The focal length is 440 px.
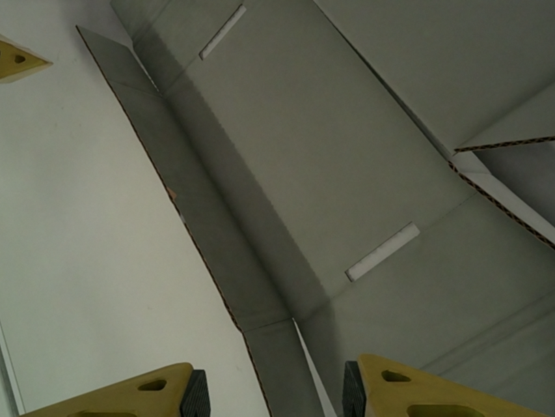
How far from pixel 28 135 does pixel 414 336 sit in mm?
297

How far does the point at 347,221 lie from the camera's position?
0.188m

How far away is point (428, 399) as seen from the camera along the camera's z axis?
67 mm

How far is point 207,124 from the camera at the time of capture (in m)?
0.230

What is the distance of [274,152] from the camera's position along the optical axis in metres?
0.208

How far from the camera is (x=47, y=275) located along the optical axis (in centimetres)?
29.4

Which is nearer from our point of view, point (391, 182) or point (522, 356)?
point (522, 356)

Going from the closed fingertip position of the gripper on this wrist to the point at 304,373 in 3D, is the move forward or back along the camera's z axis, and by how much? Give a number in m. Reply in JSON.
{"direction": "forward", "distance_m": 0.094}

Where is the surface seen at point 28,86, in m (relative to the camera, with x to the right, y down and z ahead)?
(-0.185, -0.091, 0.323)

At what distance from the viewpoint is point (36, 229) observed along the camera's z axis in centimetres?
30.5

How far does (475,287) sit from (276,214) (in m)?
0.088

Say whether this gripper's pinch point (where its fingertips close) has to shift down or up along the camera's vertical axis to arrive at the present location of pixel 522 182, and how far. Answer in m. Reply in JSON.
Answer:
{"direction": "up", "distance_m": 0.043}

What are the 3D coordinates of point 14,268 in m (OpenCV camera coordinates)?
(-0.191, 0.043, 0.315)

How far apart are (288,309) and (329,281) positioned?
0.077ft

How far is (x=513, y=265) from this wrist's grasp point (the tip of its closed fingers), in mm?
100

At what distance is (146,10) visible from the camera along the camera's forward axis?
0.259 m

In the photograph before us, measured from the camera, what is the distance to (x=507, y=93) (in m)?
0.131

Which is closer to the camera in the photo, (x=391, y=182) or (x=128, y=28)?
(x=391, y=182)

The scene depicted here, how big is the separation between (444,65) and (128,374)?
0.223m

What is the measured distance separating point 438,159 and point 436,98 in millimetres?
40

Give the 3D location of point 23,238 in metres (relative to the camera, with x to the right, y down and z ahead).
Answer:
(-0.183, 0.022, 0.312)

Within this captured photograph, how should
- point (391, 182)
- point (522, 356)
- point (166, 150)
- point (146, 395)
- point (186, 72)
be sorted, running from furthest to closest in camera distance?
1. point (186, 72)
2. point (166, 150)
3. point (391, 182)
4. point (522, 356)
5. point (146, 395)

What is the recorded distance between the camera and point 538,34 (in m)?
0.133

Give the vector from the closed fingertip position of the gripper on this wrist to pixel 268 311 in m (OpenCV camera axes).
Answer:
(-0.004, 0.009, 0.096)

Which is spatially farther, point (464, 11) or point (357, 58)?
point (357, 58)

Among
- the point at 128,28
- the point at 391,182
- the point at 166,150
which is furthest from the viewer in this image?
the point at 128,28

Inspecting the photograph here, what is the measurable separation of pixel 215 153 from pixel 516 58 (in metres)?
0.139
